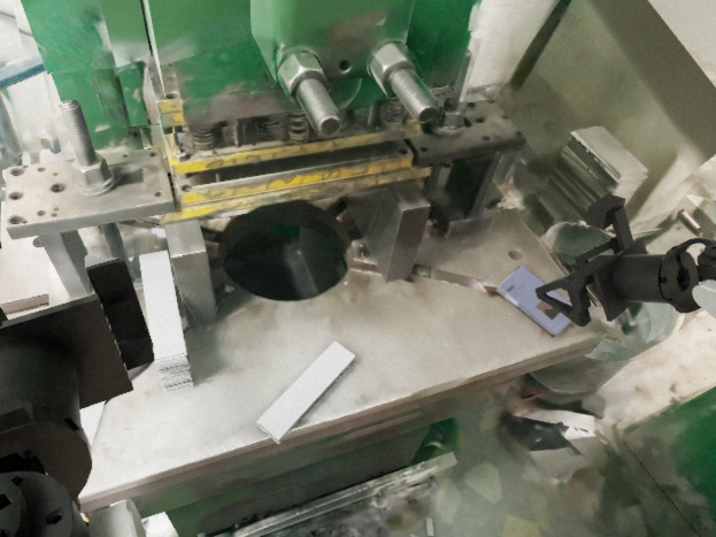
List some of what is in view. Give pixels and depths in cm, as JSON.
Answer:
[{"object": "stacked strips", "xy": [166, 340], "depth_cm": 62.4}]

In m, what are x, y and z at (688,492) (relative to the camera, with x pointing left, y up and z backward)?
(-0.891, -0.604, -1.477)

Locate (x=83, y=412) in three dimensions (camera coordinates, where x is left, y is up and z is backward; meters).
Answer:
(0.333, -0.174, -0.641)

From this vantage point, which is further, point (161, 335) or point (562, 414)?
point (562, 414)

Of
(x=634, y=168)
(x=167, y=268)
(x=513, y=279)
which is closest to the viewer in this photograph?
(x=167, y=268)

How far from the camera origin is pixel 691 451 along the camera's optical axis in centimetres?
155.5

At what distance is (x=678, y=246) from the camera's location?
0.602 meters

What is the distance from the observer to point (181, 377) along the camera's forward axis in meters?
0.659

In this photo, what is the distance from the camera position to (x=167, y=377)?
0.645 metres

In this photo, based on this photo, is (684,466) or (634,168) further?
(634,168)

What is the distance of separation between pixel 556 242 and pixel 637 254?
38.91 inches

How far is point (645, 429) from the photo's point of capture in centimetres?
158.1

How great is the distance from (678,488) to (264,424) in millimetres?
1349

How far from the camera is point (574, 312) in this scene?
2.192 ft

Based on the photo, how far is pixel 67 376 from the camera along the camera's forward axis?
0.258 m

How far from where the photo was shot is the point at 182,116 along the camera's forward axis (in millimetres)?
549

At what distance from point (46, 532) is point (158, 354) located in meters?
0.461

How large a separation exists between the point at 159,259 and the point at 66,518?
0.558 meters
